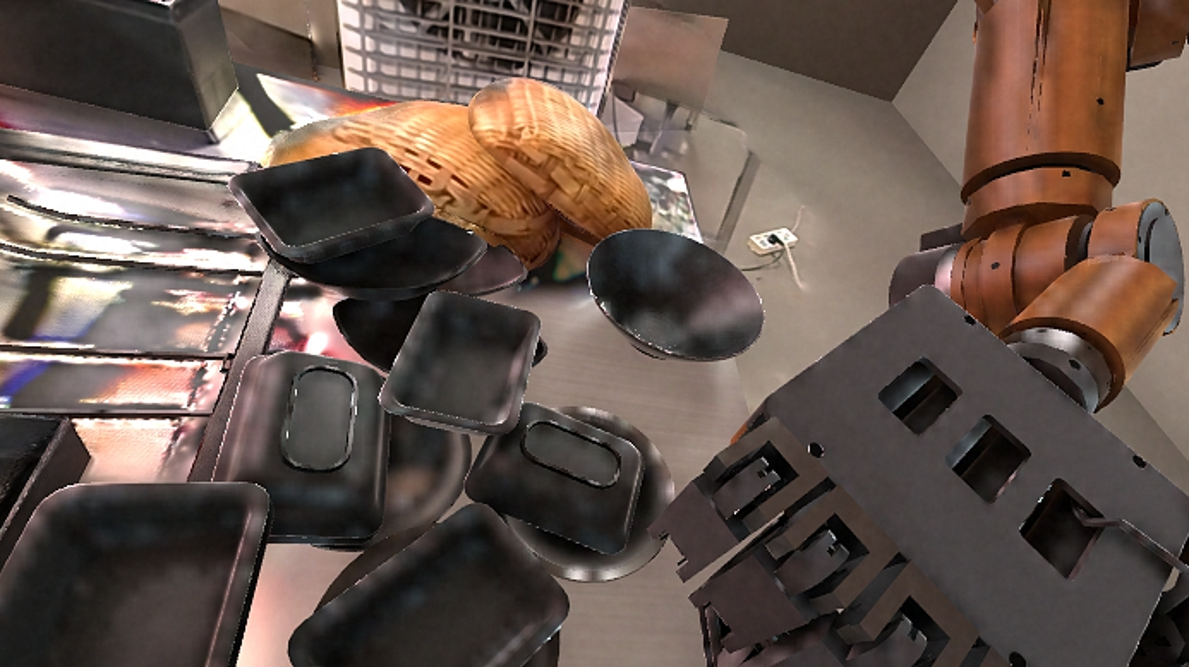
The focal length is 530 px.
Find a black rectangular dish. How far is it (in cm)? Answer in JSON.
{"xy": [326, 468], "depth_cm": 22.5}
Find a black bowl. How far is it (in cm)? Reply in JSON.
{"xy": [676, 319], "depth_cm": 43.2}
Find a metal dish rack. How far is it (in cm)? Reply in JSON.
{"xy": [253, 343], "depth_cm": 28.0}
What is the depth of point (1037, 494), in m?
0.18
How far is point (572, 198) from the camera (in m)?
0.40
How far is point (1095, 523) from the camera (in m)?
0.18
